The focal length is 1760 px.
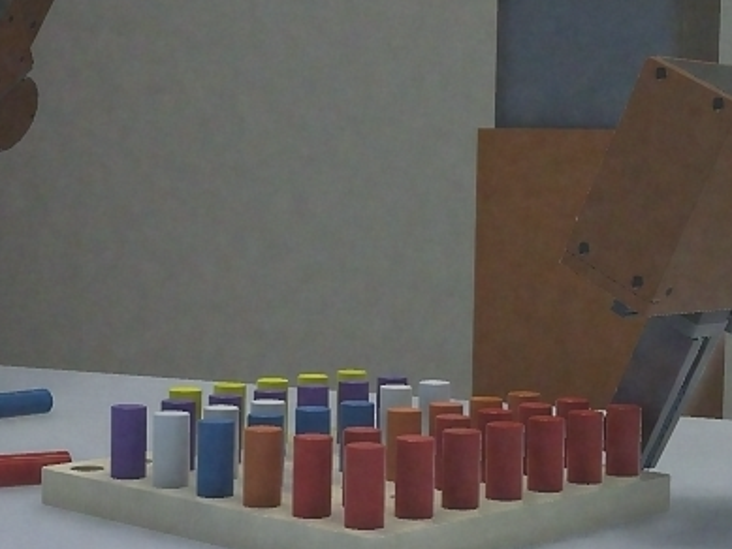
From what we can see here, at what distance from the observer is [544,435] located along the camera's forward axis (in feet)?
2.251

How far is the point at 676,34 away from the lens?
42.71 inches

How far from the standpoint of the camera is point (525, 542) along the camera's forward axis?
66.1cm

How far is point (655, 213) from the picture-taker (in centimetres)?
64.8

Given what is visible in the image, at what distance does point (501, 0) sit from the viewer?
112.7 centimetres

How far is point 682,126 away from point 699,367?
0.437 feet

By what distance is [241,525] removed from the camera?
64.2cm

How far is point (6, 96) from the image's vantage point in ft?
4.295

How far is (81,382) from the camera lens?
113.8 centimetres

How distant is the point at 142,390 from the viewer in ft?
3.627

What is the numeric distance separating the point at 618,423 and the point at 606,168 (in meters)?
0.121

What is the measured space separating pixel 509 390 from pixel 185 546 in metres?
0.499

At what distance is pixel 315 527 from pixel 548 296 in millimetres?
519

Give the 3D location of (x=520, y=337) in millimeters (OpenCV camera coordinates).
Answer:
(98, 40, 1121)

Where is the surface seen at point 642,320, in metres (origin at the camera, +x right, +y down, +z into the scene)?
(0.171, 0.029, 1.087)

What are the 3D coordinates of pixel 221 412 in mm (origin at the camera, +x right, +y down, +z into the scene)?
(-58, 55, 700)

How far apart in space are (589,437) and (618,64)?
44.1cm
